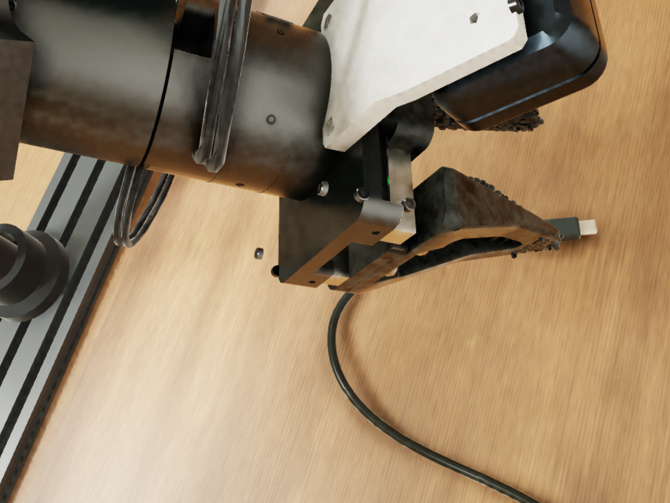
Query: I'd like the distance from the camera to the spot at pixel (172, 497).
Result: 32.6 centimetres
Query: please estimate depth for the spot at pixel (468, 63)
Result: 16.0 centimetres
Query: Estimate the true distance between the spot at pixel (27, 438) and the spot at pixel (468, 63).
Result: 31.1 centimetres
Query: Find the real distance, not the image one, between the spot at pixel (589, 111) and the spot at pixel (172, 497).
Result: 28.7 centimetres
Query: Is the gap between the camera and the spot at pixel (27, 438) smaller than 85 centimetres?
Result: yes
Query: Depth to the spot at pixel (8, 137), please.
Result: 15.5 centimetres
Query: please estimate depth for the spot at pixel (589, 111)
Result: 35.1 centimetres
